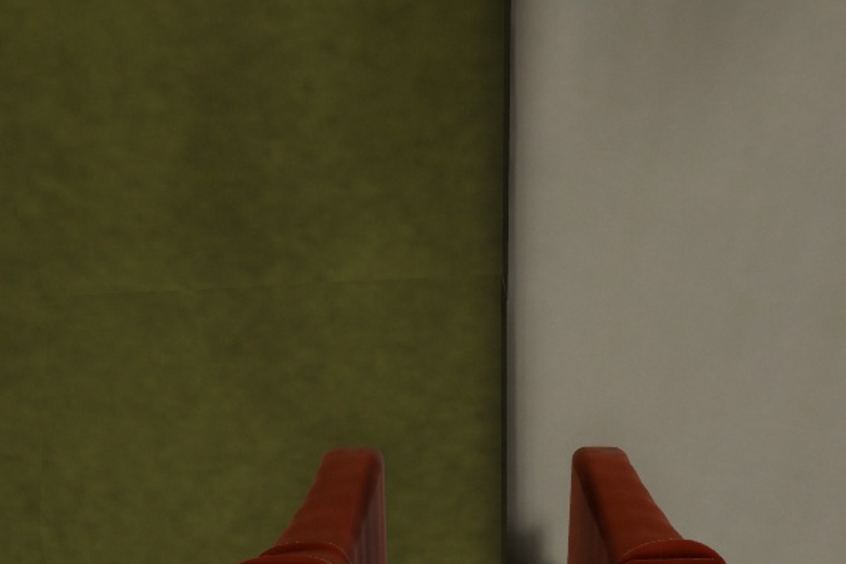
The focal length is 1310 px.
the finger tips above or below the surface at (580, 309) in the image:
Below.
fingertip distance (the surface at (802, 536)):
8.6 cm.
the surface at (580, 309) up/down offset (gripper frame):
1.7 cm up.
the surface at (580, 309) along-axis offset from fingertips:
4.0 cm.
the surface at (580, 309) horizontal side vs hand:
Right.
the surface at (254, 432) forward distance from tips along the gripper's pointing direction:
2.9 cm.
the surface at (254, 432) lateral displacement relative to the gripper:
3.7 cm to the left.
